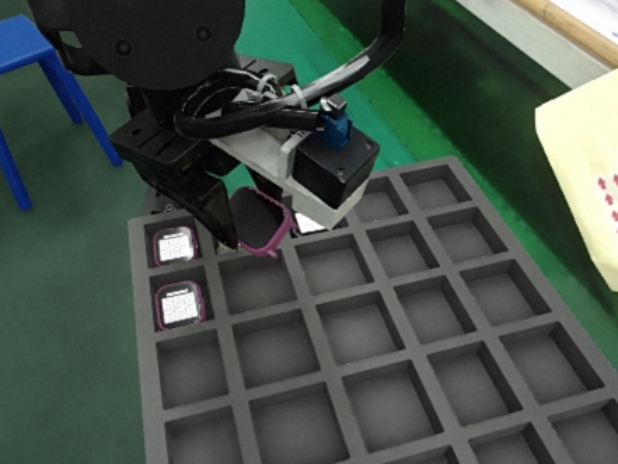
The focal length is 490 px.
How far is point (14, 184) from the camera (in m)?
1.595
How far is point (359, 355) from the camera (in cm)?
41.0
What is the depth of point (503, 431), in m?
0.351
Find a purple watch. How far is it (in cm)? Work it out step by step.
Pixel: (257, 223)
Endpoints: (242, 247), (272, 199)
Size in pixels = √((272 - 242)² + (247 - 199)²) = 57 px
True size ≈ 4.0 cm
Depth = focal length × true size / size in pixels = 490 × 4.0 / 57 = 34.4 cm
